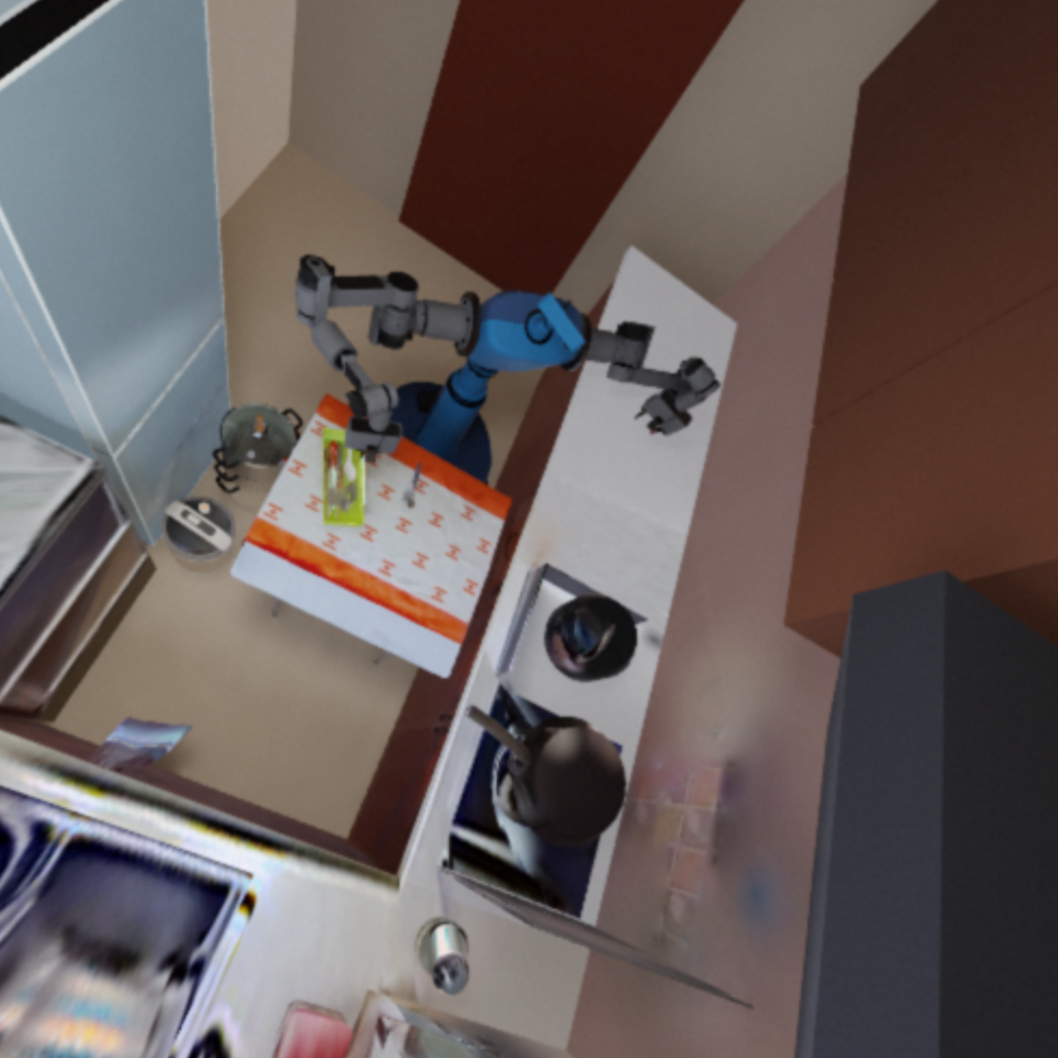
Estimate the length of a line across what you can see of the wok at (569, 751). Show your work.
Actual size ≈ 26.1 cm
Edge pixels: (513, 783), (602, 733)
Size in pixels = √((602 - 513)² + (783 - 733)²) = 102 px
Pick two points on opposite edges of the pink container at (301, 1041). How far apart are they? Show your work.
Actual size ≈ 15.5 cm
Edge pixels: (276, 1029), (347, 1053)
Size in pixels = √((347 - 276)² + (1053 - 1029)²) = 75 px
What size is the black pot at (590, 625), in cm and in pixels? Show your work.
Actual size ≈ 25.9 cm
Edge pixels: (544, 638), (636, 638)
Size in pixels = 636 - 544 = 92 px
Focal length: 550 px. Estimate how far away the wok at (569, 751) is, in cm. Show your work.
Distance from the camera = focal length · actual size / size in pixels = 550 · 26.1 / 102 = 140.7 cm
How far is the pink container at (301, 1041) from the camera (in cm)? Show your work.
Distance from the camera = focal length · actual size / size in pixels = 550 · 15.5 / 75 = 113.7 cm
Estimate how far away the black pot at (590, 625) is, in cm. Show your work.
Distance from the camera = focal length · actual size / size in pixels = 550 · 25.9 / 92 = 154.8 cm
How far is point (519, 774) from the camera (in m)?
1.333
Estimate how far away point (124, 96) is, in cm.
90.0
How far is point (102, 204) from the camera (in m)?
0.971
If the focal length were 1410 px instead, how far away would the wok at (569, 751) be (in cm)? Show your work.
Distance from the camera = focal length · actual size / size in pixels = 1410 · 26.1 / 102 = 360.8 cm
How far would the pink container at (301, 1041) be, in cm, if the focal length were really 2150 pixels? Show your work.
Distance from the camera = focal length · actual size / size in pixels = 2150 · 15.5 / 75 = 444.3 cm
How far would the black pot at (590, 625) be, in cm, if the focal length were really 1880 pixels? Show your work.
Distance from the camera = focal length · actual size / size in pixels = 1880 · 25.9 / 92 = 529.3 cm
